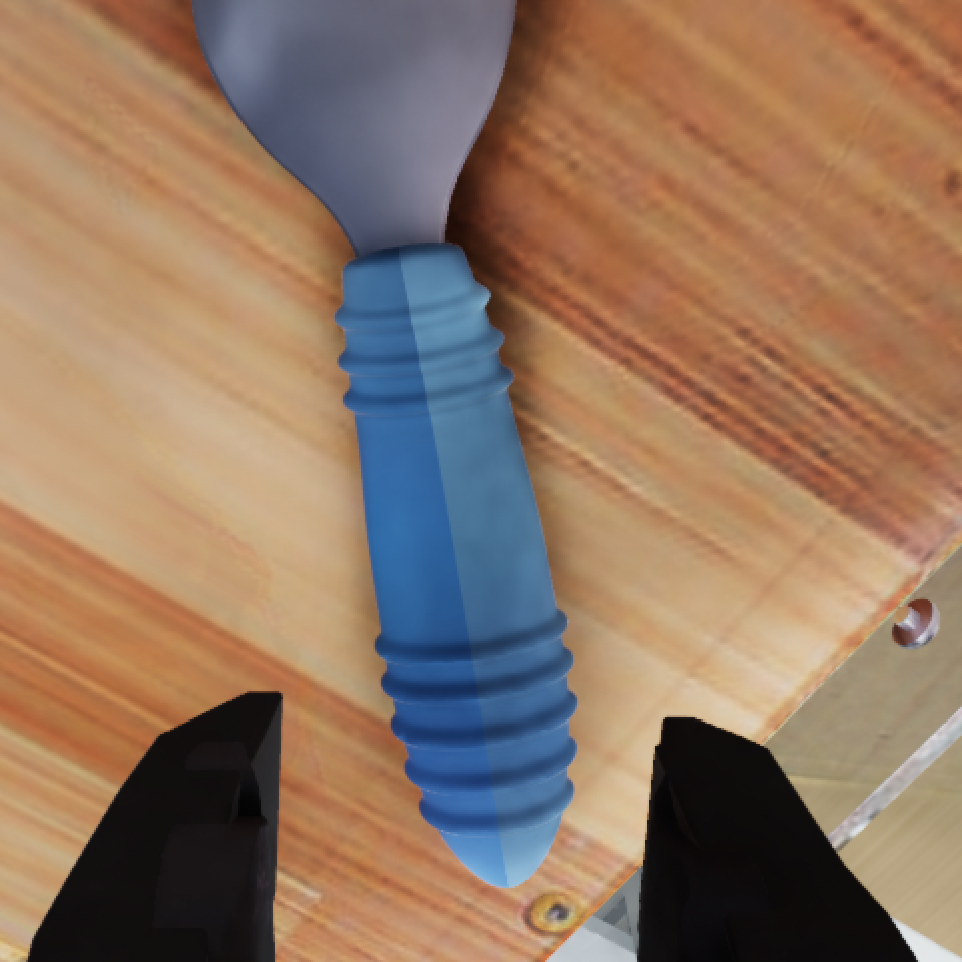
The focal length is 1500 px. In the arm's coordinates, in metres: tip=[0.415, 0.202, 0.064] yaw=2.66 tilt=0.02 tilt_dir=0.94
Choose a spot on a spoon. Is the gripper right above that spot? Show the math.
Spoon: at (457, 638)
Spot straight below the gripper: (447, 643)
Error right in the picture ≈ 0.002 m
Error up in the picture ≈ 0.001 m
Picture right, in the arm's axes = (cos(yaw), sin(yaw)) = (cos(2.66), sin(2.66)) = (-0.886, 0.463)
Picture up, in the arm's axes = (-sin(yaw), cos(yaw)) = (-0.463, -0.886)
Move = error right * picture right + error up * picture up = 0.002 * (-0.886, 0.463) + 0.001 * (-0.463, -0.886) = (-0.002, 0.000) m
New position = tip + move = (0.415, 0.202) + (-0.002, 0.000) = (0.413, 0.202) m
Length of the move = sqrt((-0.002)^2 + 0.000^2) = 0.002 m
Lined up (within 0.02 m)? 0.002 < 0.02, so yes
